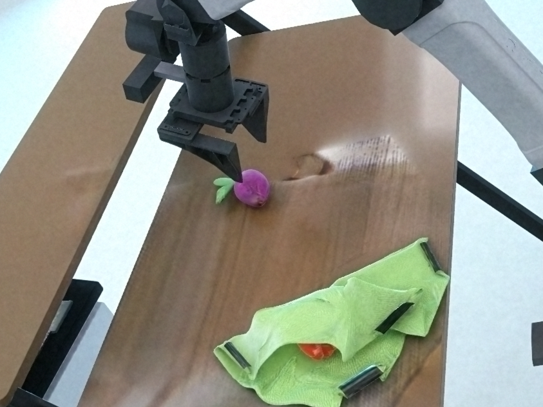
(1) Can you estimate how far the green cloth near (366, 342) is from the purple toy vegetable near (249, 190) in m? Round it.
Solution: 0.31
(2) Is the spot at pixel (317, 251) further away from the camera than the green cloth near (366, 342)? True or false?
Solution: true
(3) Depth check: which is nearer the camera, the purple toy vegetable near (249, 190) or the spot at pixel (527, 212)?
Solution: purple toy vegetable near (249, 190)
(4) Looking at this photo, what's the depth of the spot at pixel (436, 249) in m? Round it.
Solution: 0.91
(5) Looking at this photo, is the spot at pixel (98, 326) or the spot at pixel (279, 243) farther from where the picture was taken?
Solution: spot at pixel (98, 326)
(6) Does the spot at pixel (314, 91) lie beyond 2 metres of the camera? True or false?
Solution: false
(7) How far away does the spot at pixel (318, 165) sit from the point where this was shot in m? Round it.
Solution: 1.09
